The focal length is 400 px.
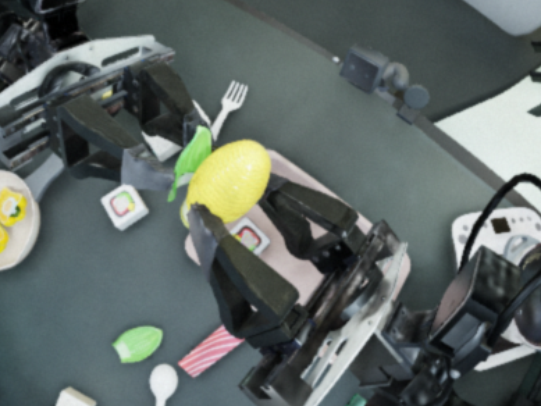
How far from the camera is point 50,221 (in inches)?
16.28

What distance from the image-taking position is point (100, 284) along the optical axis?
1.323 ft

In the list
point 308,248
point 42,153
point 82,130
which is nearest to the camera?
point 82,130

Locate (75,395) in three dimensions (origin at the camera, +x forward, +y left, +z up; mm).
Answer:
(357, 208, -206)

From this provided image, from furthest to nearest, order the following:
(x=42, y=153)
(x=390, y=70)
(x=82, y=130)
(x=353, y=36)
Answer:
1. (x=353, y=36)
2. (x=390, y=70)
3. (x=42, y=153)
4. (x=82, y=130)

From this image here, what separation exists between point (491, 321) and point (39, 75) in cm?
29.0

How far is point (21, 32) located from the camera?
0.244 meters

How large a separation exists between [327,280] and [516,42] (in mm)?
946

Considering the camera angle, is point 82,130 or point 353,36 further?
point 353,36

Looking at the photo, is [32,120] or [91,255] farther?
[91,255]

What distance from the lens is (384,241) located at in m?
0.272

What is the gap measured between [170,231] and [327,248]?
0.223 meters

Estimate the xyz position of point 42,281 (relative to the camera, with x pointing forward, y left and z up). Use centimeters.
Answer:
(39.6, 25.9, -8.8)

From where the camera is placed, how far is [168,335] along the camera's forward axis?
0.398 metres

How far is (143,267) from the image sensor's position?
41.3 cm

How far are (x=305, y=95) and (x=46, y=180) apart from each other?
321mm

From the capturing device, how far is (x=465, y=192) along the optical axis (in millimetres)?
470

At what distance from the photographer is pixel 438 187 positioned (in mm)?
468

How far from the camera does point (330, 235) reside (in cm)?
26.4

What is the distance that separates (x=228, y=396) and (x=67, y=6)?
391mm

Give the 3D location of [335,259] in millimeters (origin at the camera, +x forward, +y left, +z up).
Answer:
(259, -43, -37)

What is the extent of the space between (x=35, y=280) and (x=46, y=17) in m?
0.303

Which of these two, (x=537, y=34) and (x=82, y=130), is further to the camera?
(x=537, y=34)
